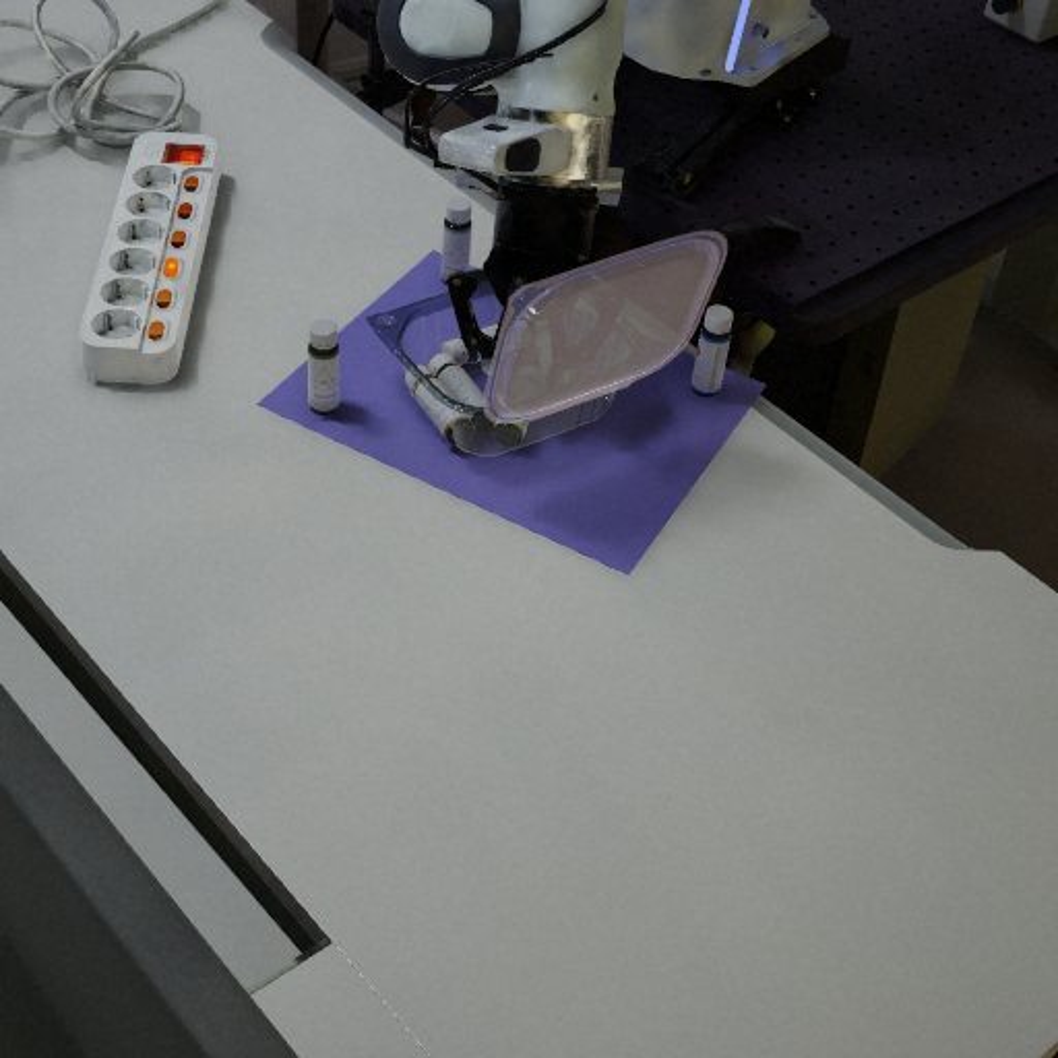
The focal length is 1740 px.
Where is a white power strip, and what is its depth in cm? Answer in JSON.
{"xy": [172, 178], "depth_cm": 153.5}
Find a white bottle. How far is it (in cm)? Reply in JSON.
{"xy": [451, 232], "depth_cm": 145.8}
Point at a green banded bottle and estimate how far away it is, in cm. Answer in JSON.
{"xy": [319, 401], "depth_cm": 135.2}
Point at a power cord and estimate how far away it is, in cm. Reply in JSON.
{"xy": [114, 141], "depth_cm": 158.2}
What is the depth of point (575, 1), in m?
1.235
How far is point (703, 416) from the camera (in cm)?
140.0
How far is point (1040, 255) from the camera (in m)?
2.574
